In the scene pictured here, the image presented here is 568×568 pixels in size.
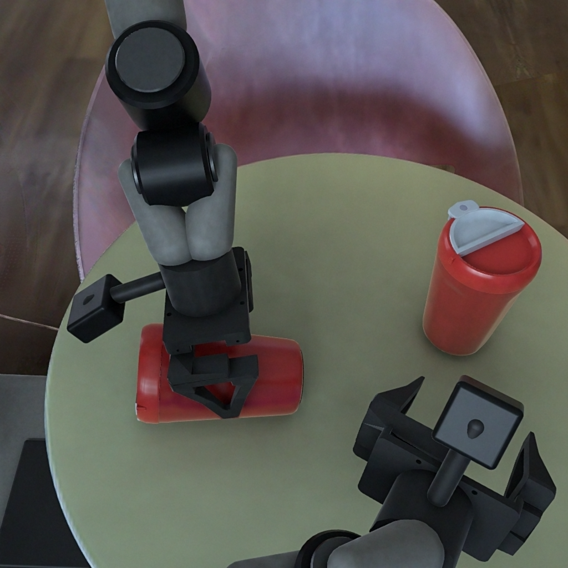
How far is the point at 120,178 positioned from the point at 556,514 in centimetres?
45.2

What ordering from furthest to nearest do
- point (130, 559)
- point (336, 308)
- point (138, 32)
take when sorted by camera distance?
point (336, 308) → point (130, 559) → point (138, 32)

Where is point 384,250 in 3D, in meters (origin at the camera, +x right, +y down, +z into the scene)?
(0.112, -0.037, 0.743)

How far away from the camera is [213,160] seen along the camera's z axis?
466mm

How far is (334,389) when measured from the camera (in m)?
0.636

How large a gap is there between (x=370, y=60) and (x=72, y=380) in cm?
65.8

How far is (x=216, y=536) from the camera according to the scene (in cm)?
55.0

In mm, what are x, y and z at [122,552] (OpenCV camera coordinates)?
(-130, 216, 540)

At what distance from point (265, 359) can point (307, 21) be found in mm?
633

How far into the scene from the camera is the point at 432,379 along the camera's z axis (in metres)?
0.646

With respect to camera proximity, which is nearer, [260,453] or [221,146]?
[221,146]

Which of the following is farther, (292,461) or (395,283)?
(395,283)

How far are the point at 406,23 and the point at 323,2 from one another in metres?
0.128

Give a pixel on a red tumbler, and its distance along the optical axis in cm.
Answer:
(472, 313), 58.9 cm

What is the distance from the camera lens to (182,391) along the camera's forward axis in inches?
19.91

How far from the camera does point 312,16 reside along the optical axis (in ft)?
3.283

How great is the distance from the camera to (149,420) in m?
0.563

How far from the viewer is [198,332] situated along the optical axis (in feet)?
1.627
